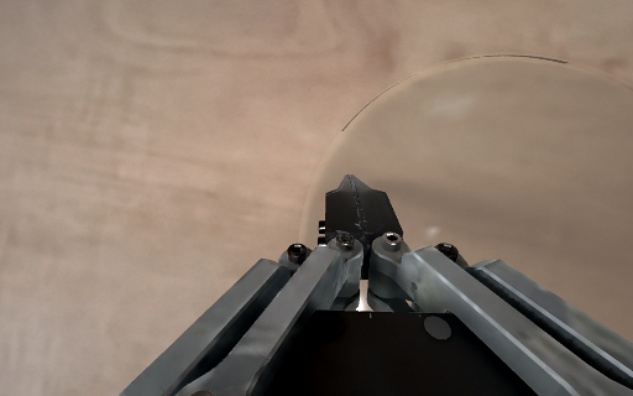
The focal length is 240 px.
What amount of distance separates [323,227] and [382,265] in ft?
0.10

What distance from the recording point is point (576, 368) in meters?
0.03

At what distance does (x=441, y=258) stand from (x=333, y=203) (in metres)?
0.04

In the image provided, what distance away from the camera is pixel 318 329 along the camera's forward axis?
0.150 ft

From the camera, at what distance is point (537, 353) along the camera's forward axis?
35 mm

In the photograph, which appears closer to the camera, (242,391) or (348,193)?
(242,391)

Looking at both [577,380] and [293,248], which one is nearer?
[577,380]

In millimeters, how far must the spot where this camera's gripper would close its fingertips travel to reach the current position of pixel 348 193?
39

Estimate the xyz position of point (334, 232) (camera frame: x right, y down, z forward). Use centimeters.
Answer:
(0.5, 1.0, 7.5)

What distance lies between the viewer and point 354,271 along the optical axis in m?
0.07

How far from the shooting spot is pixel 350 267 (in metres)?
0.06

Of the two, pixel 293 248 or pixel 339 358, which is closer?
pixel 339 358

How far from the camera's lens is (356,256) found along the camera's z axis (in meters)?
0.06

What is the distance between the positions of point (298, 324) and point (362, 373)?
0.01 m

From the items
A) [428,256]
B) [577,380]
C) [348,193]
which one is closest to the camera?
[577,380]

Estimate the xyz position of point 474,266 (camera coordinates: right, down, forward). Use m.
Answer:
(0.034, 0.015, 0.052)

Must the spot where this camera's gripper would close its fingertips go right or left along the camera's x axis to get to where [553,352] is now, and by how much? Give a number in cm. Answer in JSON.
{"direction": "right", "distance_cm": 1.7}

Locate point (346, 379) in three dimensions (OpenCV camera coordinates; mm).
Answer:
(5, 28, 38)

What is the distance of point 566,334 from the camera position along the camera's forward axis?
0.04 m

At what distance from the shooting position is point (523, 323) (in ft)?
0.13

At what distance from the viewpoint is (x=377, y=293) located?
0.07m

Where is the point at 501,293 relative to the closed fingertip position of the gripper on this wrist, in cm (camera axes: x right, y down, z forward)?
(1.8, 3.0, -8.7)

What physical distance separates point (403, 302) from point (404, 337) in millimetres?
28

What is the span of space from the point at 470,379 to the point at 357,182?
0.268 ft

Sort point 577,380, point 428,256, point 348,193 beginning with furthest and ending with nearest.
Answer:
1. point 348,193
2. point 428,256
3. point 577,380

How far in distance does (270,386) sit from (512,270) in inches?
1.95
